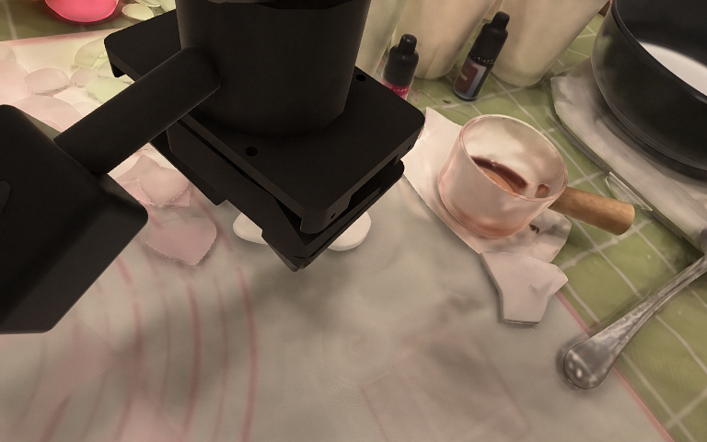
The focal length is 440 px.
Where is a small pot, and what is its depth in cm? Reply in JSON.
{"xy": [504, 175], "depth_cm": 29.0}
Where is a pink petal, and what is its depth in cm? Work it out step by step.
Location: (178, 241)
Opposite edges: (145, 241), (214, 241)
Apparent size = 214 - 145 = 69 px
Actual size ~ 3.4 cm
Depth = focal length * actual size / apparent size = 440 * 3.4 / 69 = 21.7 cm
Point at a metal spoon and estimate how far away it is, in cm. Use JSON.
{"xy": [604, 350], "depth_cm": 23.5}
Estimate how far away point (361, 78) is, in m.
0.172
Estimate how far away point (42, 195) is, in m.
0.100
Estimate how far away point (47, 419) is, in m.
0.177
